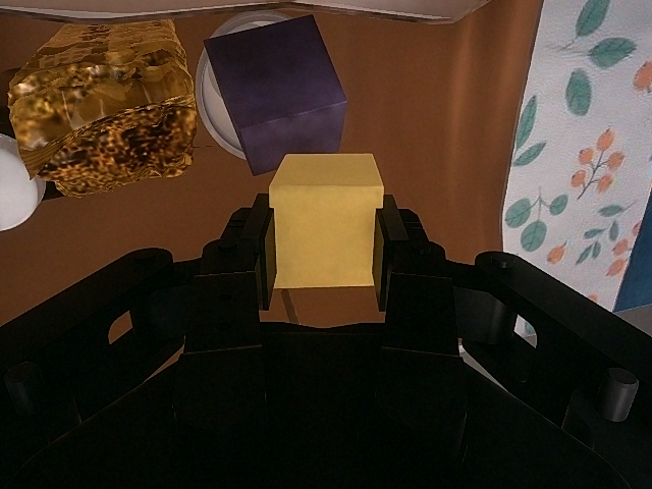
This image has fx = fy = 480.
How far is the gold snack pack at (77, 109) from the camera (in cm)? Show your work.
True size ≈ 5.9 cm
Edge pixels: (12, 124), (193, 84)
Apparent size = sqrt((193 - 12)^2 + (124 - 84)^2) = 185 px
Depth = focal length * true size / apparent size = 480 * 5.9 / 185 = 15.3 cm
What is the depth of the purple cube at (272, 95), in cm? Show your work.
True size ≈ 5.2 cm
Edge pixels: (227, 110), (336, 74)
Apparent size = sqrt((336 - 227)^2 + (110 - 74)^2) = 115 px
Depth = focal length * true size / apparent size = 480 * 5.2 / 115 = 21.7 cm
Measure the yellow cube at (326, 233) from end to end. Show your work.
True size ≈ 4.6 cm
Edge pixels: (326, 154), (326, 287)
Apparent size = 287 - 154 = 133 px
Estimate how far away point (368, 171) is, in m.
0.151
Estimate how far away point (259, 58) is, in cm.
22.0
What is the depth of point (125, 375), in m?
0.105
